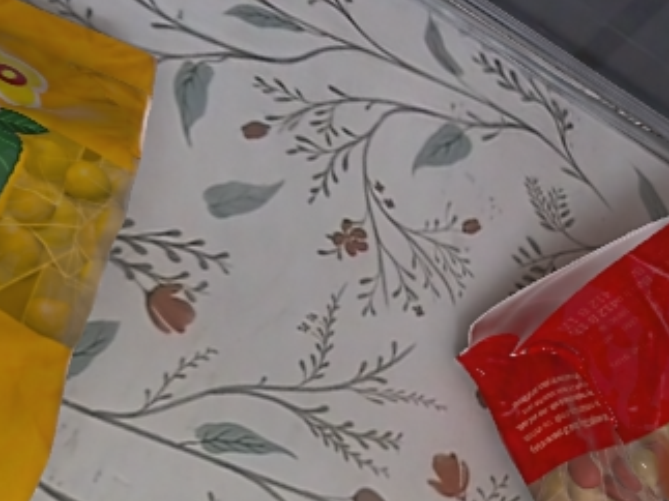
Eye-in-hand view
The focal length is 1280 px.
How far away from the viewer does the spot at column 454, row 166 sit?
48.1cm.
Judging from the image, how far is the spot at column 574, row 253 from the spot at column 46, row 441?
25.0cm.
Is the spot at column 46, row 441 nearer than 70cm to the camera or not?
Yes.
How far into the scene is the spot at column 239, row 17, counting from the camera?
46.5cm.
Checking: how far is the spot at column 239, row 17 from the spot at column 454, row 166?
9.5cm.
